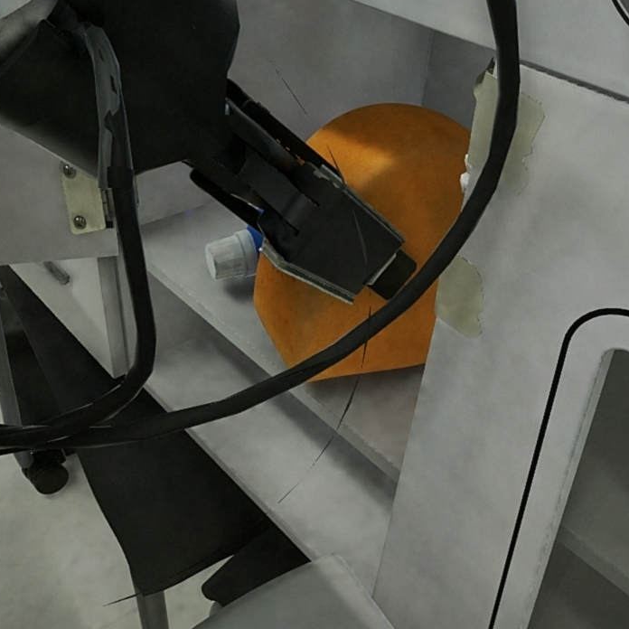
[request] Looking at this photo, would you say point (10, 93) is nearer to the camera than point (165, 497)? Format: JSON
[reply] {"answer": true}
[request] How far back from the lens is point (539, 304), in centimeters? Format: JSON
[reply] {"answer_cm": 18}
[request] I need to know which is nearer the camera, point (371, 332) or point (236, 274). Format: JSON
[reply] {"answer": "point (371, 332)"}
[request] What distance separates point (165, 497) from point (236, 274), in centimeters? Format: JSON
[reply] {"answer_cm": 19}
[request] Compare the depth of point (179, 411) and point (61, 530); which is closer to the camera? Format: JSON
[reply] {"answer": "point (179, 411)"}
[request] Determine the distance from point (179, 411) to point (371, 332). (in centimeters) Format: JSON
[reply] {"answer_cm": 6}
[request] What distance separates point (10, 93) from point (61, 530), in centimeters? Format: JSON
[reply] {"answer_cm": 91}
